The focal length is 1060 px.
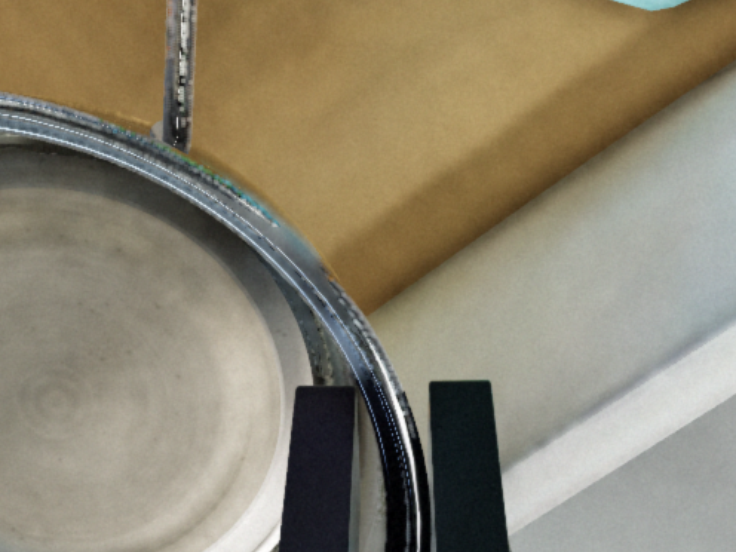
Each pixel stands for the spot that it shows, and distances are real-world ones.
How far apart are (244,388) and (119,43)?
9.6 centimetres

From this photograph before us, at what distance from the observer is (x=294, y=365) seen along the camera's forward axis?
0.144 meters

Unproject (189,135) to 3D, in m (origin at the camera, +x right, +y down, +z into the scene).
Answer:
(-0.018, -0.014, 0.109)

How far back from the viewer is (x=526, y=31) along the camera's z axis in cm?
20.7

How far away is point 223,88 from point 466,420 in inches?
4.65

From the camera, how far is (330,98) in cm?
21.4

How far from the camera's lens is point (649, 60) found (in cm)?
21.2

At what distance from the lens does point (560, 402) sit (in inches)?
6.94

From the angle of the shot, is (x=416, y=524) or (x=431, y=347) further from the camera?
(x=431, y=347)

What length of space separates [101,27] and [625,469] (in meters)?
0.794

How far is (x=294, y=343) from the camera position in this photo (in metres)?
0.143

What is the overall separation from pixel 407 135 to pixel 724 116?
63 mm

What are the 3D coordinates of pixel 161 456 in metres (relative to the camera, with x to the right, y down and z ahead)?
(-0.028, 0.024, 0.150)

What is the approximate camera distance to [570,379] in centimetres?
17.9

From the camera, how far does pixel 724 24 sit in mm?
209

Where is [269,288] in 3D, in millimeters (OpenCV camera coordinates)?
(-13, 2, 140)

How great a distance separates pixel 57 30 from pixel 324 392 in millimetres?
123

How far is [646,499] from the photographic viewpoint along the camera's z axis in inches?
37.12

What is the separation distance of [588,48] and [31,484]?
0.428ft
